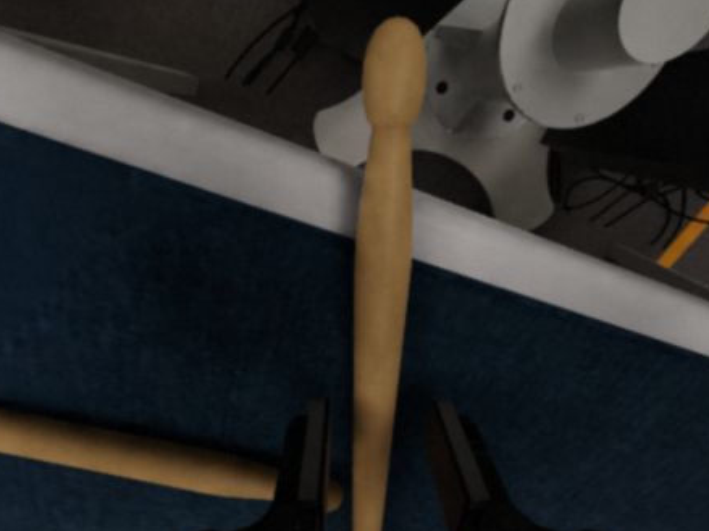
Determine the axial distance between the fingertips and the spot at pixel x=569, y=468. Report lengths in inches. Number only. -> 0.7
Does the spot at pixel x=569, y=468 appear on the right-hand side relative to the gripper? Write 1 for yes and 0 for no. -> 1
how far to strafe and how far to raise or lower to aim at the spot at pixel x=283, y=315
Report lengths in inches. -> 1.3 left, 1.4 up
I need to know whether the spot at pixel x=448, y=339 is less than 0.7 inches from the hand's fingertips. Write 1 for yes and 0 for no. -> 0
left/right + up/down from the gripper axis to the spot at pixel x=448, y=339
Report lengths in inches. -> 1.0 right, 1.0 up
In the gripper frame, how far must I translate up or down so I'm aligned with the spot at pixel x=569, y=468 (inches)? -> 1.9 down
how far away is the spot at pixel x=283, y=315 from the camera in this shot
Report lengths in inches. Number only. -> 4.7
